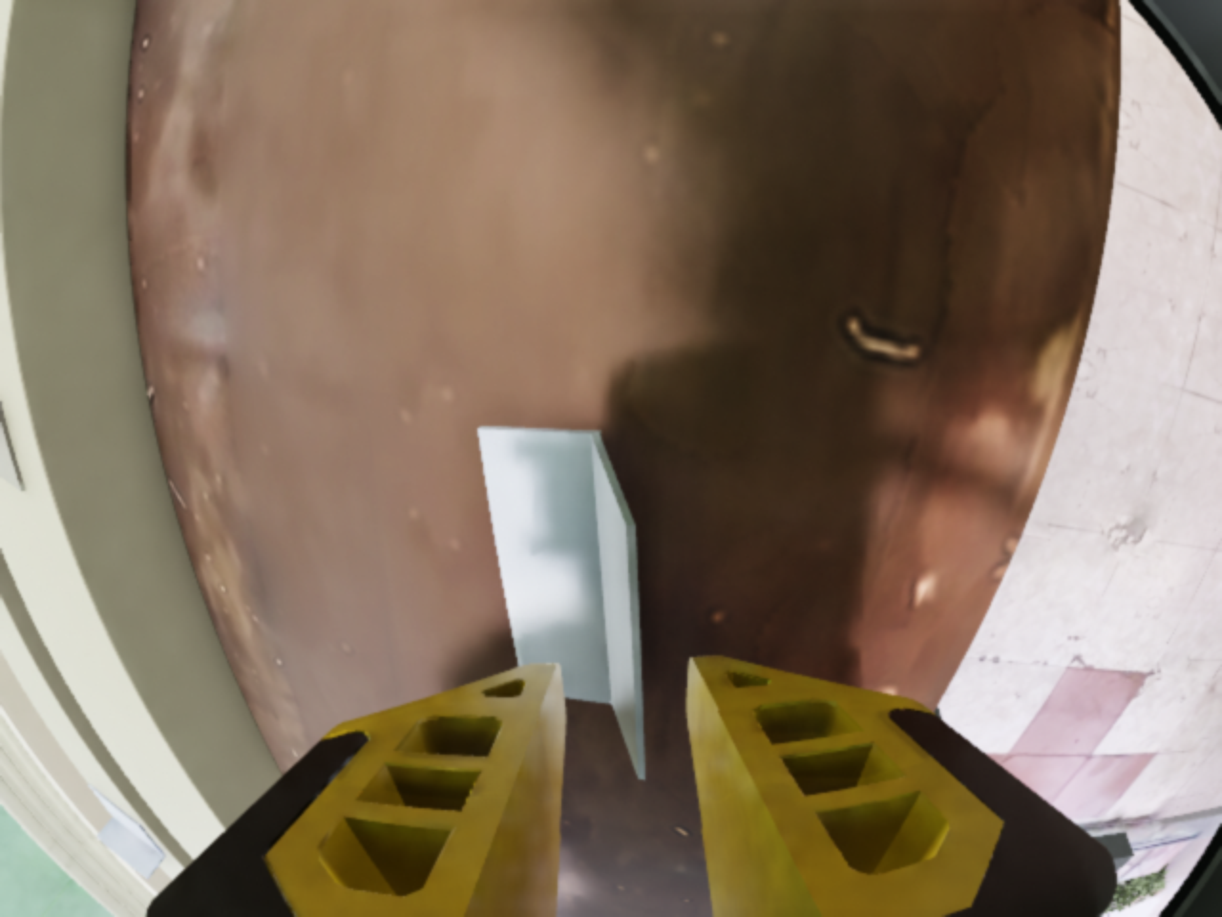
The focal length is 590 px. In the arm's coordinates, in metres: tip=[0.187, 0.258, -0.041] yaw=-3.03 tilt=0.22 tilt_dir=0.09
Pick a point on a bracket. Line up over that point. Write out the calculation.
Bracket: pixel (539, 533)
Spot straight below the gripper: (634, 652)
Gap right in the picture ≈ -0.020 m
Gap up in the picture ≈ 0.015 m
Picture right, in the arm's axes = (cos(yaw), sin(yaw)) = (cos(-3.03), sin(-3.03)) = (-0.994, -0.111)
Picture up, in the arm's axes = (-sin(yaw), cos(yaw)) = (0.111, -0.994)
Move = gap right · picture right + gap up · picture up = -0.020 · (-0.994, -0.111) + 0.015 · (0.111, -0.994) = (0.022, -0.013) m
Target = tip + move = (0.187, 0.258) + (0.022, -0.013) = (0.209, 0.245) m
Distance to move = √(0.022² + (-0.013)²) = 0.026 m
Lined up before the move (within 0.02 m)? 0.026 ≥ 0.02, so no
